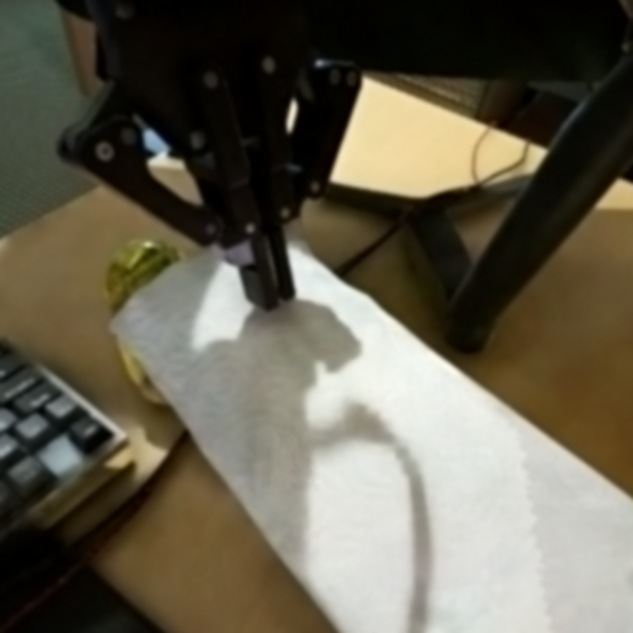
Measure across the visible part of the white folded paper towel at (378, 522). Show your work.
True span ~ 13.8 cm
Edge pixels: (303, 586), (512, 409)
Span in the image = sqrt((512 - 303)**2 + (586 - 409)**2) = 274 px
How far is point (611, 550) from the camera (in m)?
0.240
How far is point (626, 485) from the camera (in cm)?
37.5
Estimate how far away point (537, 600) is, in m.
0.225
